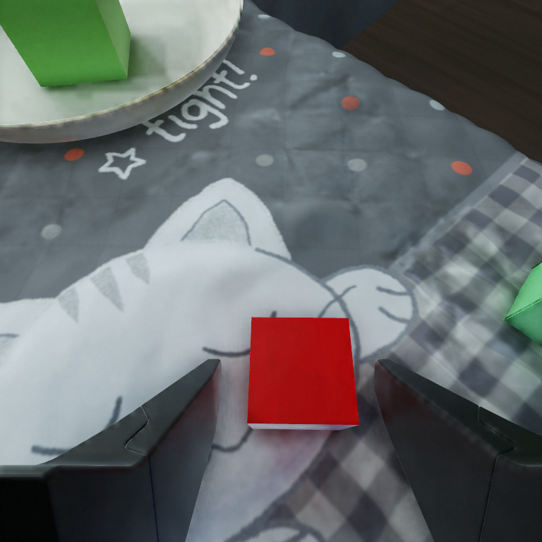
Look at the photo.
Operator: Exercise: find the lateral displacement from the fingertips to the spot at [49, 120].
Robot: Estimate: 0.129 metres left.
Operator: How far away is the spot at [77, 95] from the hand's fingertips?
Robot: Estimated at 0.197 metres.
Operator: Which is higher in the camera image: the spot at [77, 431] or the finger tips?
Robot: In the camera image, the finger tips appear higher than the spot at [77, 431].
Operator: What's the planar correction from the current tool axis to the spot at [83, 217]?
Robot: 0.095 metres left and 0.045 metres up in the gripper's own frame.
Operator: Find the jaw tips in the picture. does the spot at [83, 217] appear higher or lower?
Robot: The spot at [83, 217] is higher in the picture.
